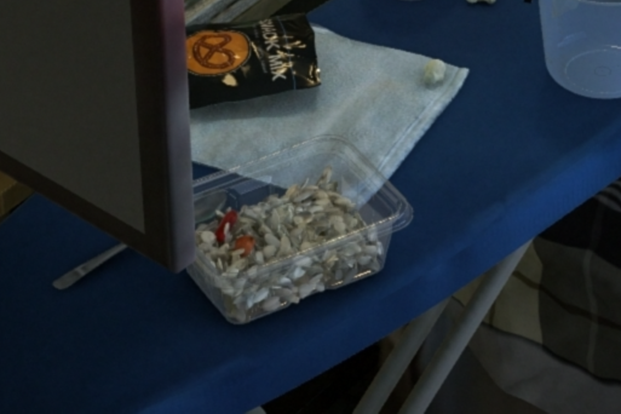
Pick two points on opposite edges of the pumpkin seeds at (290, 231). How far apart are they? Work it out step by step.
Physical size ≈ 3.4 cm
Edge pixels: (273, 228), (314, 235)
Size in pixels = √((314 − 273)² + (235 − 228)²) = 42 px
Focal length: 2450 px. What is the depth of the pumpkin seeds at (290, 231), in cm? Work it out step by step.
Distance = focal length × physical size / size in pixels = 2450 × 3.4 / 42 = 198.3 cm
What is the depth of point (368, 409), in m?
2.474
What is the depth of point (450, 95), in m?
2.241
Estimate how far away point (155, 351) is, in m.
1.967
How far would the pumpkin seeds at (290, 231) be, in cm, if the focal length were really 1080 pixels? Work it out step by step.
Distance = focal length × physical size / size in pixels = 1080 × 3.4 / 42 = 87.4 cm
